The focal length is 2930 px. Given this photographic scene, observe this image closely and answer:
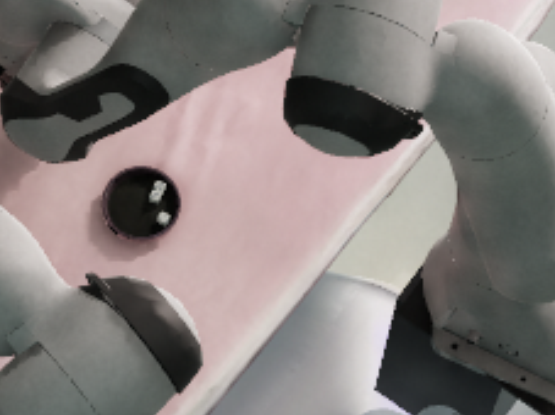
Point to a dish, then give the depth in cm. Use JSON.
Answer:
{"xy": [130, 225], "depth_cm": 306.8}

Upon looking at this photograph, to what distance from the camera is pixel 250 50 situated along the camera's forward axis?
8.158ft

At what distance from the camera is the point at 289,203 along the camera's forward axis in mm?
3088

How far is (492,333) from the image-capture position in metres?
2.98

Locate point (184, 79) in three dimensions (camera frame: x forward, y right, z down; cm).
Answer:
(258.5, -8.2, -11.3)

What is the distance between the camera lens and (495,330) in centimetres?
297.2

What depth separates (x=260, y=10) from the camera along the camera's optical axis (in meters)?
2.46

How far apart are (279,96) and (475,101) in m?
0.68

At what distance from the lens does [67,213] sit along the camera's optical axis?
3.07m

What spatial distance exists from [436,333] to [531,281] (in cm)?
36.2

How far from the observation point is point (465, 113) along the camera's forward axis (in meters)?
2.48

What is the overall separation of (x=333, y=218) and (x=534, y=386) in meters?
0.28

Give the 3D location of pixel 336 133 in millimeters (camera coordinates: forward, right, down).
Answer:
(2436, 49, -62)

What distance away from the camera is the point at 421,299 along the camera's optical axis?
10.009 feet
